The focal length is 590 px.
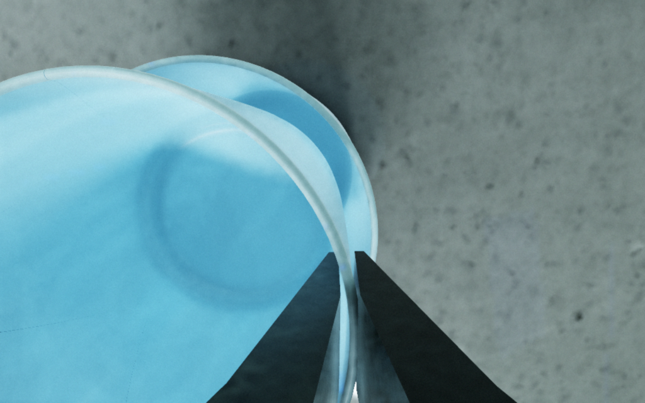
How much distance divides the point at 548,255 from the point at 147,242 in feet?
0.457

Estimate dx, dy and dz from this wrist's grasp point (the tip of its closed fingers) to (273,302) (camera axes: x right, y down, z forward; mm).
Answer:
(-18, 15, 71)

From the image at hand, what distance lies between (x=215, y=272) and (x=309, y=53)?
8.4 cm

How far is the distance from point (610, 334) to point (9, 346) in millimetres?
197

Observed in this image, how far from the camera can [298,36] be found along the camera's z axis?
0.206 m

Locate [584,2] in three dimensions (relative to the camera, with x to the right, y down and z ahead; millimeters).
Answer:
(86, -65, 193)

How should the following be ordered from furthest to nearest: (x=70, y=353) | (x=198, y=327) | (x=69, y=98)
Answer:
1. (x=198, y=327)
2. (x=70, y=353)
3. (x=69, y=98)

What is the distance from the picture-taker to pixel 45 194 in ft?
0.420

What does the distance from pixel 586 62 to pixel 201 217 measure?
136 millimetres

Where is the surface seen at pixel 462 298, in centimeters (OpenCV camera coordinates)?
(5.2, 3.6, 22.1)

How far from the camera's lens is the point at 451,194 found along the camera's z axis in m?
0.212

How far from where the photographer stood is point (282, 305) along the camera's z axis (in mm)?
167

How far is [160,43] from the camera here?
212mm

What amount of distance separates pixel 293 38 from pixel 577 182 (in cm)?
11.1

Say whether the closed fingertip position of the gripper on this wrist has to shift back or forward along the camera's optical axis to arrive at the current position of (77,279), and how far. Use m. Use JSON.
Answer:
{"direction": "forward", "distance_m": 0.043}

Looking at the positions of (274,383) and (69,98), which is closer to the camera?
(274,383)

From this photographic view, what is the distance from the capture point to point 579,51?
7.75 inches

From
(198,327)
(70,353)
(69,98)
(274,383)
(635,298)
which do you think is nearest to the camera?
(274,383)

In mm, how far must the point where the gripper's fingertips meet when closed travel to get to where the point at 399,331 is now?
28

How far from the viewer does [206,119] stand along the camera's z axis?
0.163 m

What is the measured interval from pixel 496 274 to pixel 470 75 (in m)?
0.073

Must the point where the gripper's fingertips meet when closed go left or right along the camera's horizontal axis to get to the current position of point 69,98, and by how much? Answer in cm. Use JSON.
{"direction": "left", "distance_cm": 4.7}

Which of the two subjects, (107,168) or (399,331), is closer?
(399,331)

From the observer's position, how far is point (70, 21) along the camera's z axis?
8.41 inches

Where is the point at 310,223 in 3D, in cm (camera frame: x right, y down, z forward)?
(-0.4, 0.6, 16.8)

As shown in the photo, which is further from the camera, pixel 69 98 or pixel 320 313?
pixel 69 98

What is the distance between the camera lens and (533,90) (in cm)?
20.1
